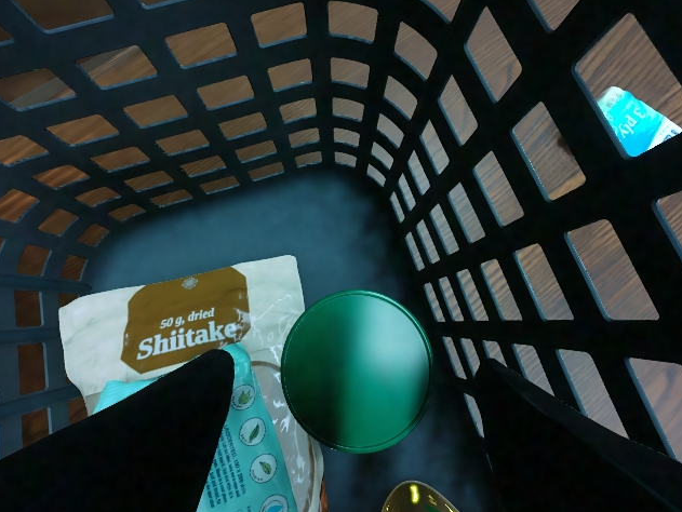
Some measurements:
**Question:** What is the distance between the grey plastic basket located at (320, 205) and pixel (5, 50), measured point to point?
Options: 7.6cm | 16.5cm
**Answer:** 16.5cm

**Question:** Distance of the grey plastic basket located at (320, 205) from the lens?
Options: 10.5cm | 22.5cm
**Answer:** 22.5cm

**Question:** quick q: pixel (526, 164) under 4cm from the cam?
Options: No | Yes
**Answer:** No

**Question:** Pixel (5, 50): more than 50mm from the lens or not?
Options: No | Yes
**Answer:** Yes

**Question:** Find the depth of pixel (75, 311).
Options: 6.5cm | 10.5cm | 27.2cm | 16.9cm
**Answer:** 16.9cm

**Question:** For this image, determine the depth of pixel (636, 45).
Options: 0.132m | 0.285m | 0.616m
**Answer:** 0.285m

